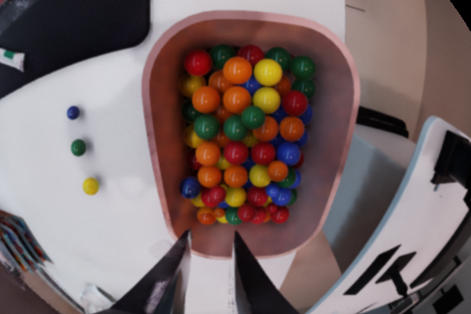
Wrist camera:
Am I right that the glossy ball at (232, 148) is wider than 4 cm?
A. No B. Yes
A
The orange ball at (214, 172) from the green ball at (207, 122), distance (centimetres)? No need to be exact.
4 cm
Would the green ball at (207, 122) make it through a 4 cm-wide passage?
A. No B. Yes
B
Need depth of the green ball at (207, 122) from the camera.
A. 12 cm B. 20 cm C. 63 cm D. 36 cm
A
